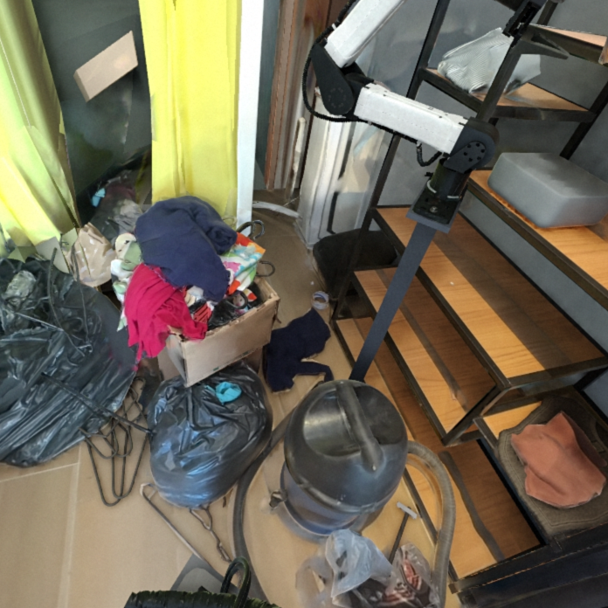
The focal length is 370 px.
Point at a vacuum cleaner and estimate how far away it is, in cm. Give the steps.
Pixel: (337, 452)
Opposite edges: (283, 444), (402, 473)
Size in pixels = sqrt((402 - 283)^2 + (473 - 444)^2) = 122 px
Physical size ≈ 28.7 cm
Distance = focal length * physical size / size in pixels = 370 * 28.7 / 122 = 87.0 cm
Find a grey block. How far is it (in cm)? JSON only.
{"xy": [555, 194], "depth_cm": 68.7}
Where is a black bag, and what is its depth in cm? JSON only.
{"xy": [12, 376], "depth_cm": 98.8}
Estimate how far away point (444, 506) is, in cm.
109.0
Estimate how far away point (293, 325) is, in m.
1.589
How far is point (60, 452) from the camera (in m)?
1.152
